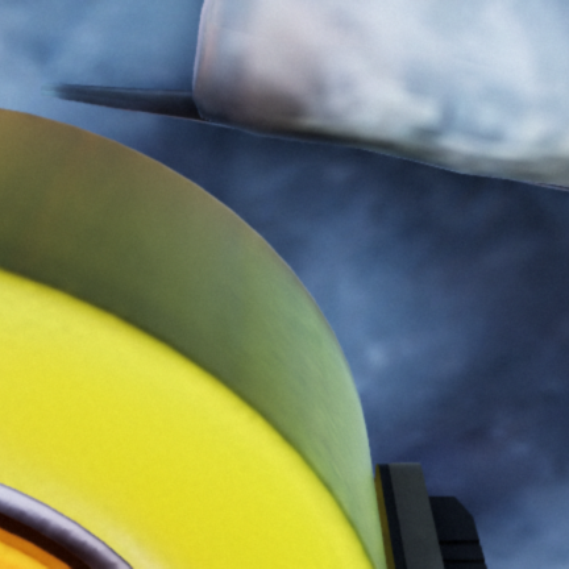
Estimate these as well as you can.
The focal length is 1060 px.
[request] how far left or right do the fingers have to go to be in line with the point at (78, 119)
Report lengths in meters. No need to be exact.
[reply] Left: 0.04 meters
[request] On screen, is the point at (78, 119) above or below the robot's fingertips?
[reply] Above
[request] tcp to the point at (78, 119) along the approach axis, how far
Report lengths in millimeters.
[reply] 94 millimeters
